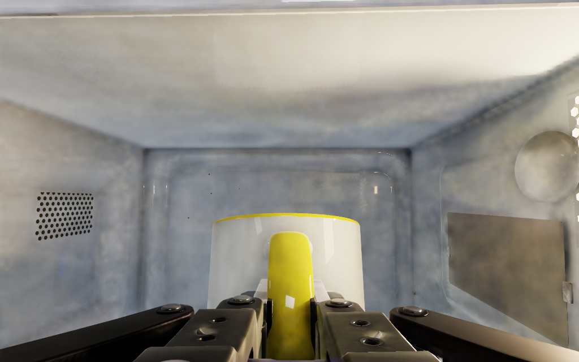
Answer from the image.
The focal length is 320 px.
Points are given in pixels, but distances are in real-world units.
The spot at pixel (x=139, y=299) from the spot at pixel (x=573, y=120), distance? No need to be exact.

14in.

Can you tell how far the spot at pixel (x=560, y=259) is from the camera? No need to be exact.

5in.

Say whether the spot at pixel (x=437, y=26) sits closer to the lens than the spot at pixel (x=150, y=288) does.

Yes.

how far behind the spot at pixel (x=444, y=337), depth-wise, is the spot at pixel (x=277, y=17)? No need to be exact.

1in.

